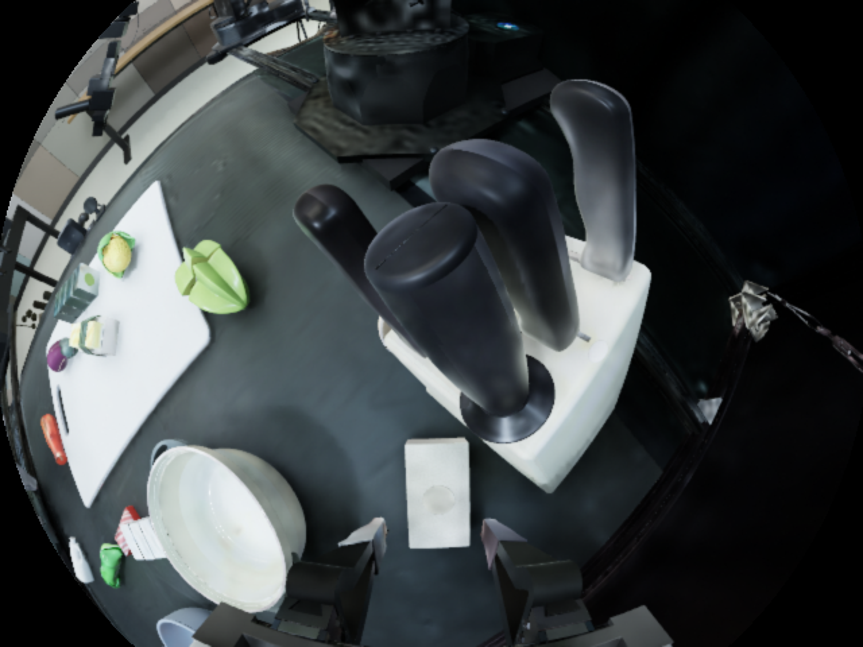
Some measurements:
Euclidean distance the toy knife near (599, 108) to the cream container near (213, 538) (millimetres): 324
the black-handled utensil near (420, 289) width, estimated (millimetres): 15
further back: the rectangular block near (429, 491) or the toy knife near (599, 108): rectangular block
